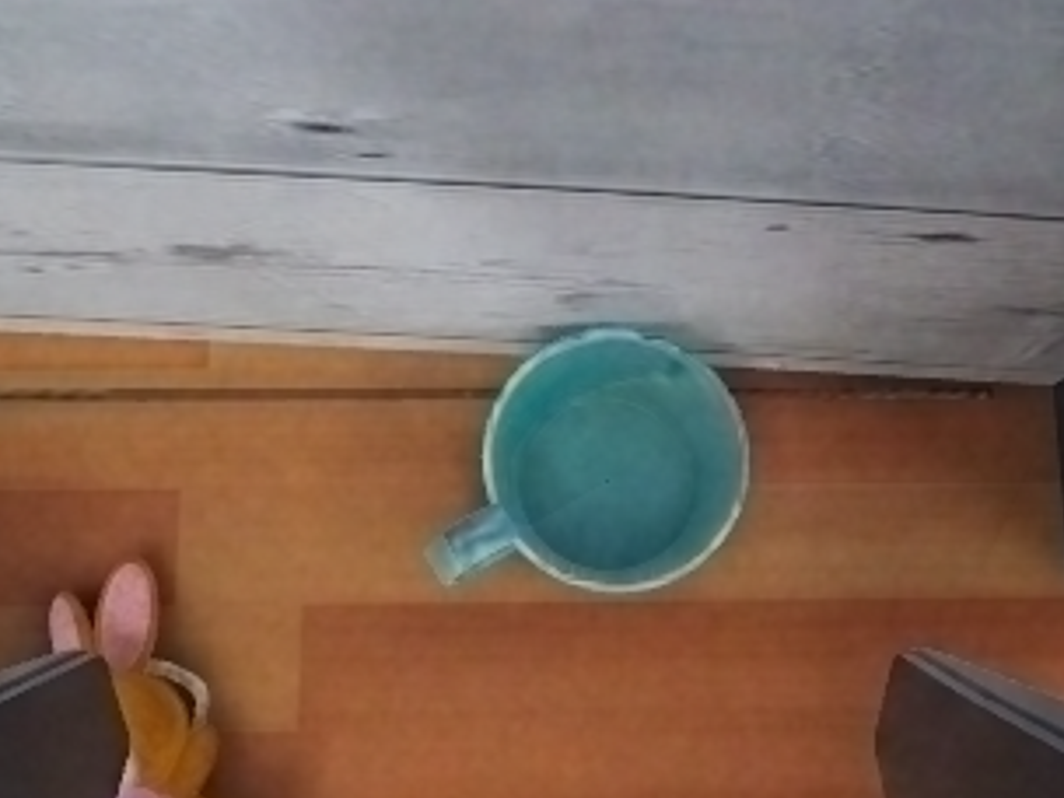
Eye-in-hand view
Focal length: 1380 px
<question>What would you say the width of the teal mug is?</question>
<answer>5.9 centimeters.</answer>
<question>How far is the teal mug from me, looking through this camera?</question>
<answer>34.2 centimeters.</answer>
